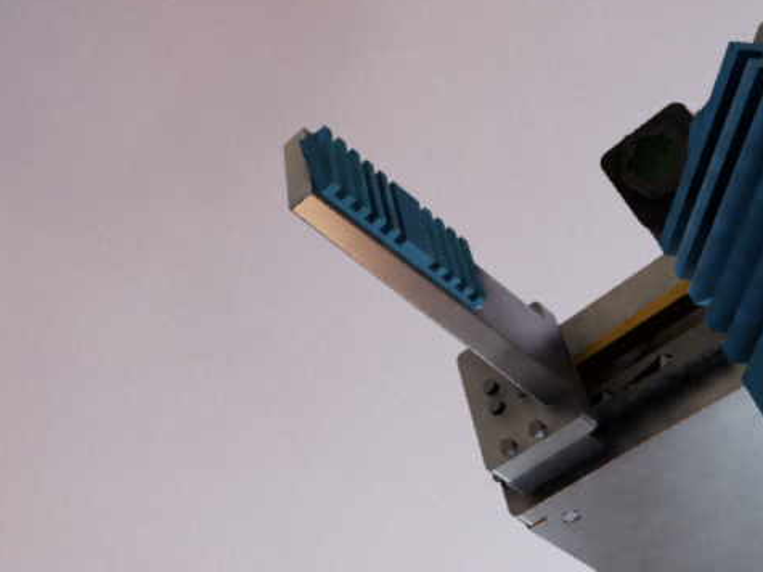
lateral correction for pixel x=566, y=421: right
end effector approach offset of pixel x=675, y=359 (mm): 78
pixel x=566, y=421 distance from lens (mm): 197
